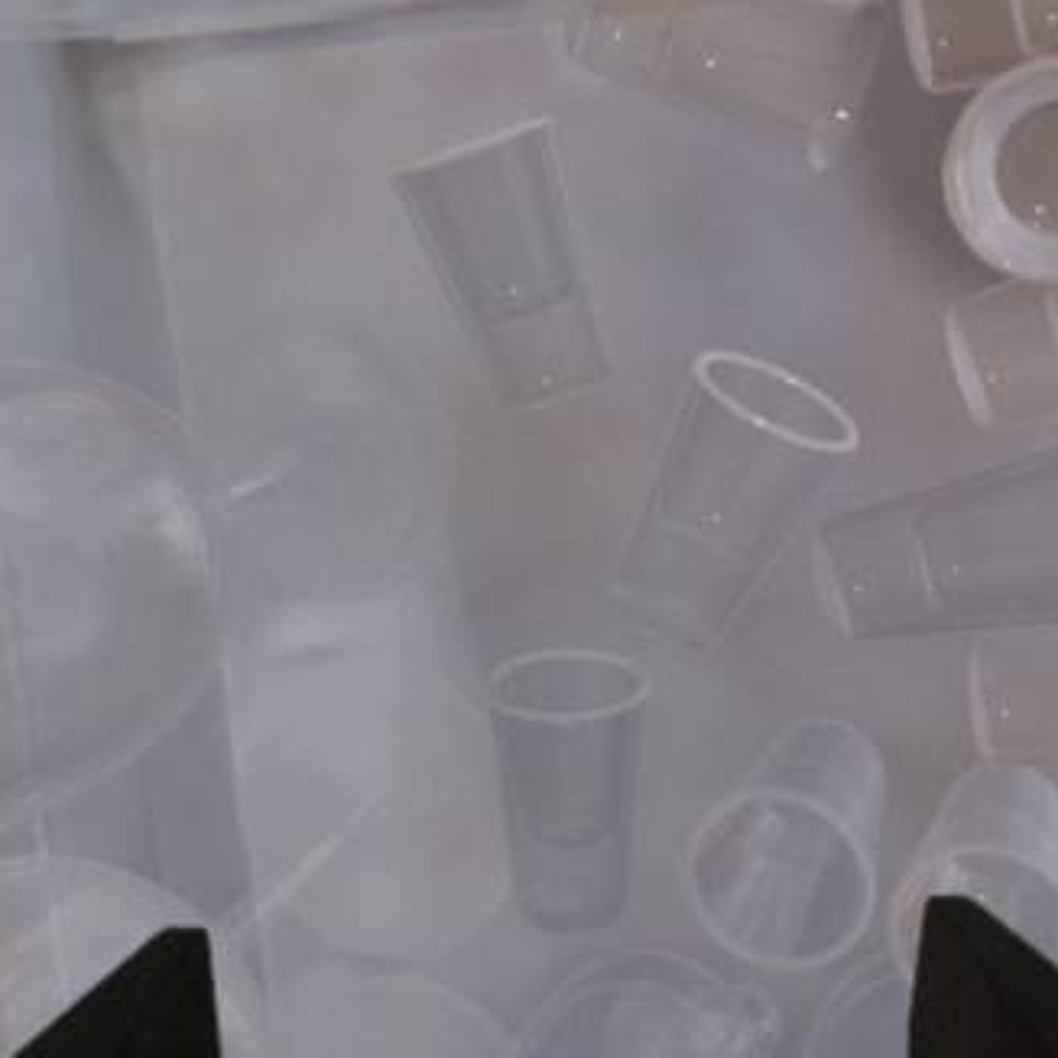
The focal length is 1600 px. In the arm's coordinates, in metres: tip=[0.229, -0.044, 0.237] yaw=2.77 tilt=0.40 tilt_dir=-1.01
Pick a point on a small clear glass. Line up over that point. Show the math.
Small clear glass: at (530, 235)
Where the gripper would land: (914, 452)
Gap right in the image ≈ -0.069 m
Gap up in the image ≈ 0.041 m
Image right, in the arm's axes = (cos(yaw), sin(yaw)) = (cos(2.77), sin(2.77)) = (-0.932, 0.363)
Image up, in the arm's axes = (-sin(yaw), cos(yaw)) = (-0.363, -0.932)
Move = gap right * image right + gap up * image up = -0.069 * (-0.932, 0.363) + 0.041 * (-0.363, -0.932) = (0.049, -0.063) m
Target = tip + move = (0.229, -0.044) + (0.049, -0.063) = (0.278, -0.107) m
Distance to move = sqrt(0.049^2 + (-0.063)^2) = 0.080 m
Already lined up (within 0.02 m)? 0.080 >= 0.02, so no
